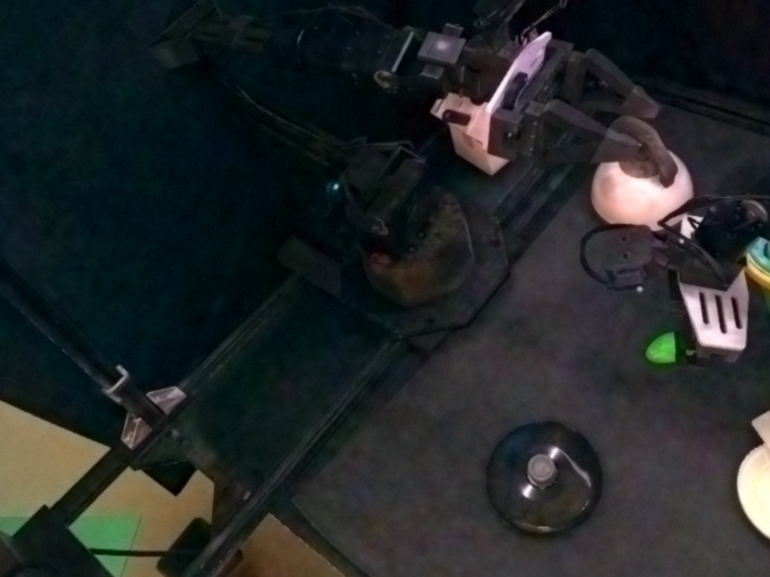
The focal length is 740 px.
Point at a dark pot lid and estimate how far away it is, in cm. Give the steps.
Location: (530, 494)
Endpoints: (544, 421), (544, 539)
Size in the image = 539 − 421 = 118 px
Physical size ≈ 11.1 cm
Distance = focal length × physical size / size in the image = 740 × 11.1 / 118 = 69.6 cm
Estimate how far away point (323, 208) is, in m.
0.93
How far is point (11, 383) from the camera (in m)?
0.70
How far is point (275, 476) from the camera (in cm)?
75.6
